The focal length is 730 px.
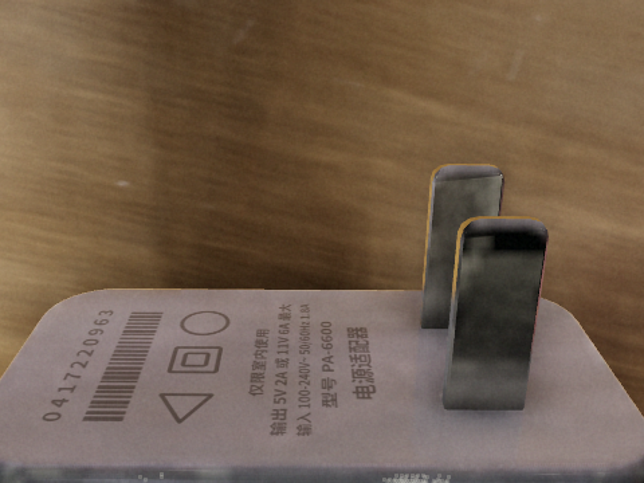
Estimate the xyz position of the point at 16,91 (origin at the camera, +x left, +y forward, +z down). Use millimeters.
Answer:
(39, 93, -19)

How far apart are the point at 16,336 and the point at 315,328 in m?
0.06

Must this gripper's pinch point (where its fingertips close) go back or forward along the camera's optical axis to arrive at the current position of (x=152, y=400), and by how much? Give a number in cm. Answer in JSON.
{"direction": "back", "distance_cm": 1.8}

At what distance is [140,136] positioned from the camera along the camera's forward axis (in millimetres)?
96

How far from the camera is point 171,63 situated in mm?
93

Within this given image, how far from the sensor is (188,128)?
96mm

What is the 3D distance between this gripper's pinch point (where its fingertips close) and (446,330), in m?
0.02

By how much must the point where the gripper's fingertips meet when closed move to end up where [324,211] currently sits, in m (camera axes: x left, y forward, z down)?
(-0.002, 0.025, -0.025)

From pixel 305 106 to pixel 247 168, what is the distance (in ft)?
0.04

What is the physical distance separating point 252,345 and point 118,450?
0.056ft

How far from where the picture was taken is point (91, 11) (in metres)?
0.09

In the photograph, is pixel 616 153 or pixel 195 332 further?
pixel 616 153

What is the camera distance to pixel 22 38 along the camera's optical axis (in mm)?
91

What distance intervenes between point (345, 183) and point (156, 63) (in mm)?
29

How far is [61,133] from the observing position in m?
0.10

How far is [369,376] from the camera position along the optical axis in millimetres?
62

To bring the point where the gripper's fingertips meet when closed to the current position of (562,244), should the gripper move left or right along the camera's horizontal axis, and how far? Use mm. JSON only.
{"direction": "right", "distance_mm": 36}

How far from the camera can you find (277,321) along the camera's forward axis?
0.232ft

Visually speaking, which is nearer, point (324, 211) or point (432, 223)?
point (432, 223)

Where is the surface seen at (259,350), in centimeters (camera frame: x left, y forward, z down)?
(0.6, 6.6, 1.0)

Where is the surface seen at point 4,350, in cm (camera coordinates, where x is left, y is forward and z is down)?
(4.7, 10.7, 1.6)

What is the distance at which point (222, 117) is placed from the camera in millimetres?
96

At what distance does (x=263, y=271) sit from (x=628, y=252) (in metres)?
0.05

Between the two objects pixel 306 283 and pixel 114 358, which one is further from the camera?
pixel 306 283

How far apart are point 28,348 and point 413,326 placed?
1.40 inches
